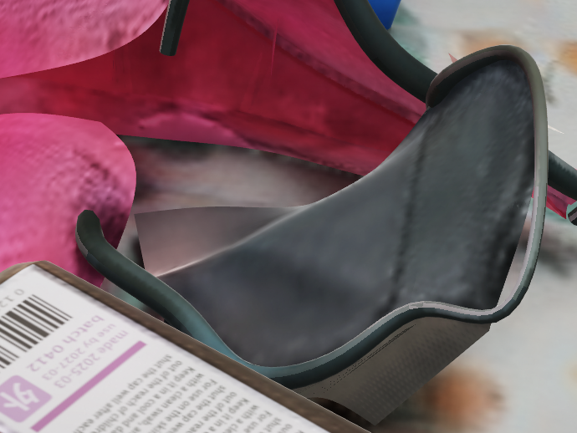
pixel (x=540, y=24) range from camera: 20.9 inches
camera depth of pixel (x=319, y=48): 17.4 inches
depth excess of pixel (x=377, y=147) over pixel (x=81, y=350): 4.3 inches
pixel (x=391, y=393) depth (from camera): 14.8 inches
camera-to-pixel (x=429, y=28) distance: 20.6 inches
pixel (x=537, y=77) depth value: 14.2 inches
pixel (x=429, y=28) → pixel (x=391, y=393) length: 7.0 inches
